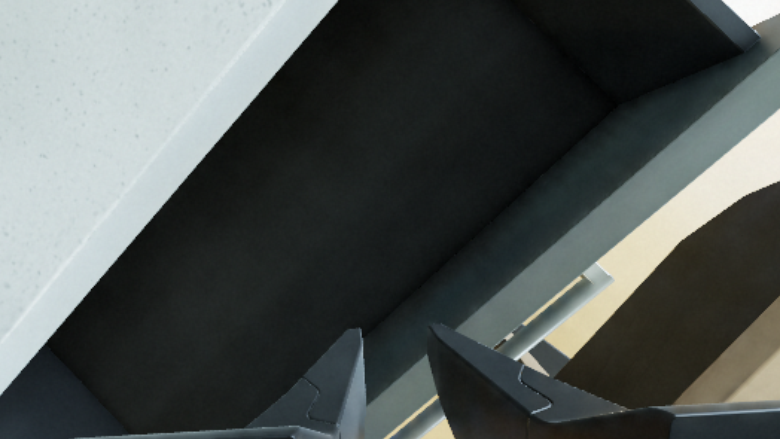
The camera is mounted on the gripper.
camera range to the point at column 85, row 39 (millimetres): 172
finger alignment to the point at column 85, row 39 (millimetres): 142 left, 111 up
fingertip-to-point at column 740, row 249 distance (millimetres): 321
